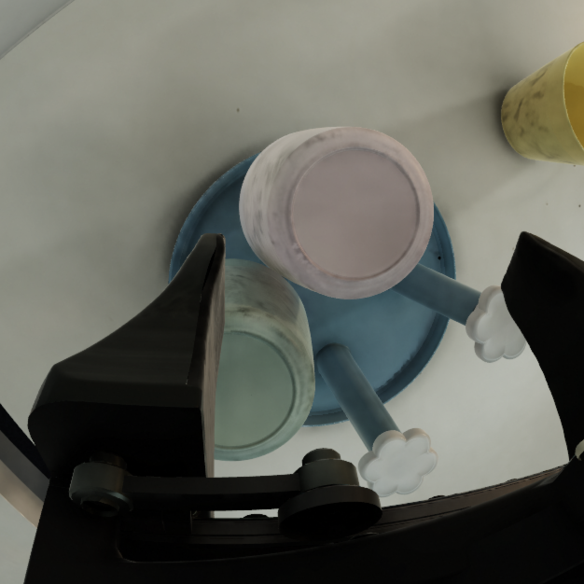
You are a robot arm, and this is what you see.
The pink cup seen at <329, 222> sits 14 cm from the camera.
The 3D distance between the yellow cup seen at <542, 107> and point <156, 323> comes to 25 cm.
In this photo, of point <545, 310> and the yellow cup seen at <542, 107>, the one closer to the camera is point <545, 310>.
